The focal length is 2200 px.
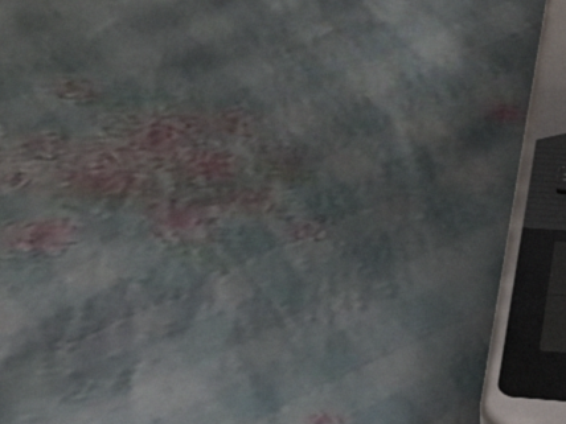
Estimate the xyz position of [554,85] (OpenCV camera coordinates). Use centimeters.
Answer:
(5.4, -2.5, 44.1)

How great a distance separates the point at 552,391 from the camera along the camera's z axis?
1.250 ft

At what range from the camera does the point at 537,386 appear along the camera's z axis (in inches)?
15.05

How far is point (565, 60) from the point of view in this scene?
0.446m

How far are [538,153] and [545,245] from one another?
0.025 m

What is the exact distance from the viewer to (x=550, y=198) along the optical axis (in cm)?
41.7

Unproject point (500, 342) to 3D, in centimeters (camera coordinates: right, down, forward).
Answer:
(3.9, 2.3, 39.1)

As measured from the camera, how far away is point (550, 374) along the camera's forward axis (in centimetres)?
38.4

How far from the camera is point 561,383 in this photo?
1.254ft

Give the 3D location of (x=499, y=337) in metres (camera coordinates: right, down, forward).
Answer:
(0.039, 0.022, 0.392)

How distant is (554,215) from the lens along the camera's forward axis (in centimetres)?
41.3

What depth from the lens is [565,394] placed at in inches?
14.98

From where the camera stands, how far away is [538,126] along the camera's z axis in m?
0.432
